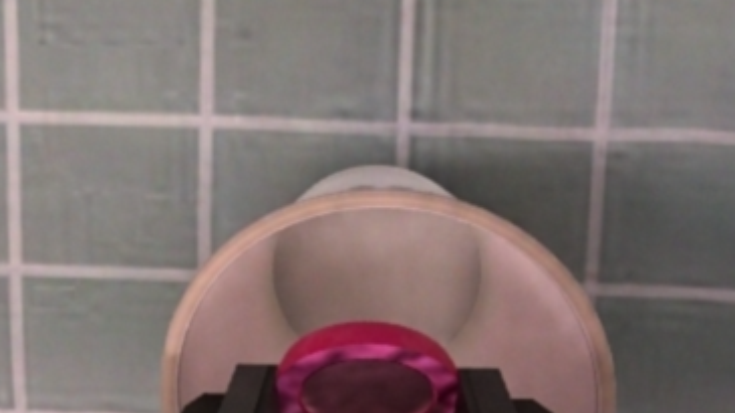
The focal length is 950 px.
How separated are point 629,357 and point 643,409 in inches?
0.57

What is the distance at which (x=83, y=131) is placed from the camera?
22.9 centimetres

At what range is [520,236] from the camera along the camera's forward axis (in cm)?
15.0

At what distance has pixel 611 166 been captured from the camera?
232 millimetres

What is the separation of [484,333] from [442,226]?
27 mm

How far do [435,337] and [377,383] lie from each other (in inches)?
3.40

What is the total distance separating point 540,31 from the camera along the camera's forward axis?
0.738ft

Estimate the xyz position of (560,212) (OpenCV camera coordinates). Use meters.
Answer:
(0.047, 0.001, 0.235)

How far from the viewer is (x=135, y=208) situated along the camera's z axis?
233 millimetres

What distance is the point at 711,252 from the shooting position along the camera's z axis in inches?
9.33

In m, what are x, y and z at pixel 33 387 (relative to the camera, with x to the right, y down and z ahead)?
(-0.086, 0.047, 0.243)

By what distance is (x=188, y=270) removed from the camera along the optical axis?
237mm

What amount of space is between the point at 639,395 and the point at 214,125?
126mm

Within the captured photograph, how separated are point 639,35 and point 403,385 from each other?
11.8cm

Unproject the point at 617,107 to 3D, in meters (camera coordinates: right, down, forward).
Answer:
(0.060, -0.024, 0.229)

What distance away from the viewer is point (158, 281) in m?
0.237

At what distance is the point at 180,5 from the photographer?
223mm

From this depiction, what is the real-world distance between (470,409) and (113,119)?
130mm
